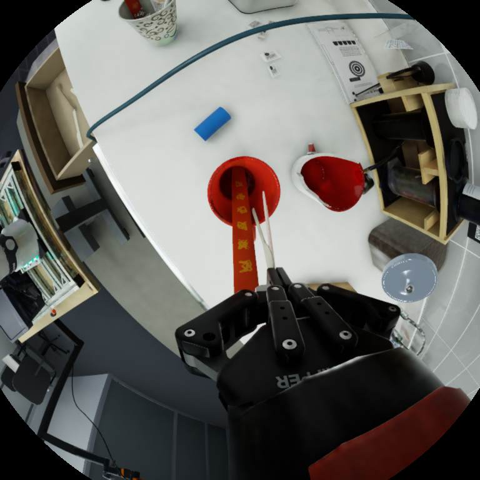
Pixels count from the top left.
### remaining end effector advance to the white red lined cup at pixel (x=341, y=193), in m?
About 0.132 metres

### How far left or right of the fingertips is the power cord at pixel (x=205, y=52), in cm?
Left by 7.0 centimetres

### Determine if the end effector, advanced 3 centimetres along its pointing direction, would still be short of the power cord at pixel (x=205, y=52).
Yes

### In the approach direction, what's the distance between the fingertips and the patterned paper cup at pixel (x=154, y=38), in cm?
About 9.7 centimetres

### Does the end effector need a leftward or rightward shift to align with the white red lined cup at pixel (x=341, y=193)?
Right

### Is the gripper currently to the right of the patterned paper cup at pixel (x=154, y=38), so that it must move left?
Yes

